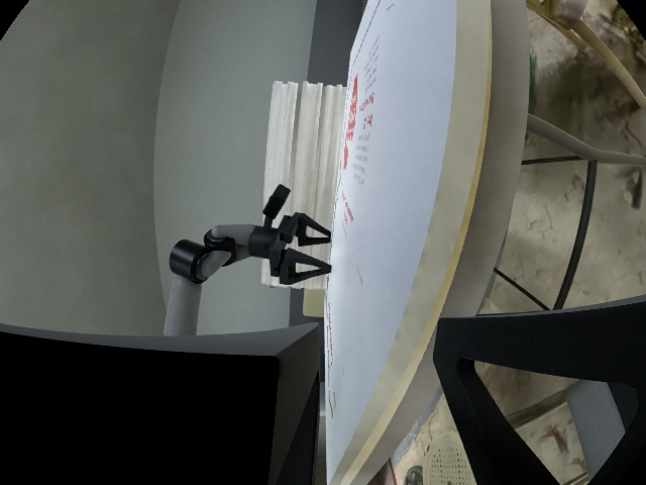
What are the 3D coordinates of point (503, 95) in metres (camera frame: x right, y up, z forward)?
(0.061, 0.050, 0.064)

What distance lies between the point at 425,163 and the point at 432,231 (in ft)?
0.07

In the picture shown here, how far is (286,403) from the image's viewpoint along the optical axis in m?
0.02

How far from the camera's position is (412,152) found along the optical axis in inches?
3.34

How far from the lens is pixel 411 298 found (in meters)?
0.08

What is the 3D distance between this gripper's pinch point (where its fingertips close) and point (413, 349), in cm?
3.1

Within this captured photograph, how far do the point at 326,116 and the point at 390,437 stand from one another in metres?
0.54

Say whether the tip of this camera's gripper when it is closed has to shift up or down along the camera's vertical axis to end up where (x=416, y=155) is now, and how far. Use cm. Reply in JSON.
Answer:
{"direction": "up", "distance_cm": 5.8}

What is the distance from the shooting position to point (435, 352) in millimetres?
68

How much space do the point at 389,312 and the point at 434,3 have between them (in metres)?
0.12

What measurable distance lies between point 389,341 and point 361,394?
52mm

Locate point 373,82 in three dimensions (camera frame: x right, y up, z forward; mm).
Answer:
(37, 116, 164)

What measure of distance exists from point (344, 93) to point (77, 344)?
584 mm

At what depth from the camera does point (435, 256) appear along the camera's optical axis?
73 mm

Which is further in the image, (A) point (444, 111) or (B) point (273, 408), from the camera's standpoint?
(A) point (444, 111)

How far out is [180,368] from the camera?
0.075 feet

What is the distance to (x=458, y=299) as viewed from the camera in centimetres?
9.4

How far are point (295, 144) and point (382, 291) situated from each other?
1.574 ft

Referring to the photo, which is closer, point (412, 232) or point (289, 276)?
point (412, 232)

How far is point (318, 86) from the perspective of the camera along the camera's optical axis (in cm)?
48.5

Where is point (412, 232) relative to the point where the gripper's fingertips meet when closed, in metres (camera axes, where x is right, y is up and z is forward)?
(0.013, 0.032, 0.012)

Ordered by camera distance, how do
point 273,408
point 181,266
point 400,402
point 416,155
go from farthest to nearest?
point 181,266 → point 400,402 → point 416,155 → point 273,408

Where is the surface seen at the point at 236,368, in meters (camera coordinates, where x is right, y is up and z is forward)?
(-0.012, -0.017, 0.032)

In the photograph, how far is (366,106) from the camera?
19.0cm

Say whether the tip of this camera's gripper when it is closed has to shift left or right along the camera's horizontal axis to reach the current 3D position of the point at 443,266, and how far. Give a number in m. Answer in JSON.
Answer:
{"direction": "right", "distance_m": 0.021}

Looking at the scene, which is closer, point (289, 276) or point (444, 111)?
point (444, 111)

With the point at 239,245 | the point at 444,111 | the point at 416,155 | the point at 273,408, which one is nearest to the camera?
the point at 273,408
